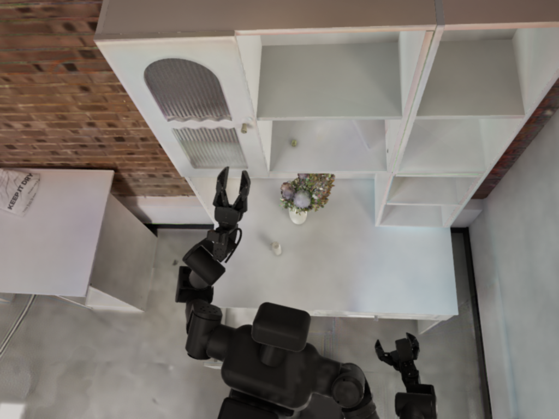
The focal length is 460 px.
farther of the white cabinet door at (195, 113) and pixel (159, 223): Pixel (159, 223)
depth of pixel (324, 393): 1.27 metres
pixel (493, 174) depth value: 2.17 metres
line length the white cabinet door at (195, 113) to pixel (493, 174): 1.54 metres
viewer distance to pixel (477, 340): 2.46 metres
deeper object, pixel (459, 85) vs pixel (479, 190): Pixel (479, 190)
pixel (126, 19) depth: 1.00 metres
